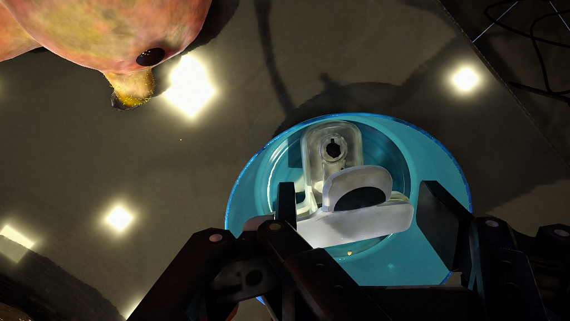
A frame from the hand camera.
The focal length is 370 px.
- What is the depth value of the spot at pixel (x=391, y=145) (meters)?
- Its depth is about 0.212 meters.
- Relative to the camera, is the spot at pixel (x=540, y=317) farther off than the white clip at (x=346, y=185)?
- No
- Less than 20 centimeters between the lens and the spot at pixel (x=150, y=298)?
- Yes
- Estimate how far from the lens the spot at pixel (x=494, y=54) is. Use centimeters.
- Roughly 108.5 centimeters from the viewpoint.
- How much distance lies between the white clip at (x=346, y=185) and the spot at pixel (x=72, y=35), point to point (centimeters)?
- It's about 12.1 centimeters.
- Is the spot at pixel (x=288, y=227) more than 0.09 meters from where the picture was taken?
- Yes
